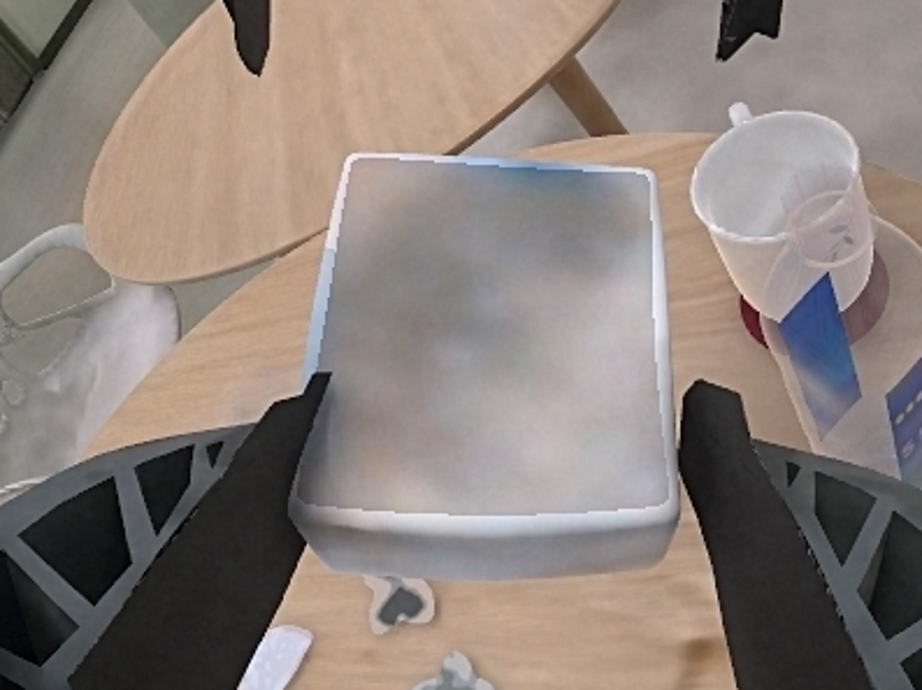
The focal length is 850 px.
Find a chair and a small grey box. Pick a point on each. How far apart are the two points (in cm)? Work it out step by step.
Chair: at (107, 356), depth: about 156.2 cm
Small grey box: at (463, 384), depth: about 11.3 cm
Difference across the image: about 78.5 cm
Depth difference = 156.2 - 11.3 = 144.9 cm
Total distance = sqrt(difference across the image^2 + depth difference^2) = sqrt(78.5^2 + 144.9^2) = 164.8 cm
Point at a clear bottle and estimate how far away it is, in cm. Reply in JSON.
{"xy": [876, 303], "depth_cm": 26.3}
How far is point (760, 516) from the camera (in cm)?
8.4
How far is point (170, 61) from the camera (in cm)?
137.8
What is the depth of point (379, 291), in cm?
12.0
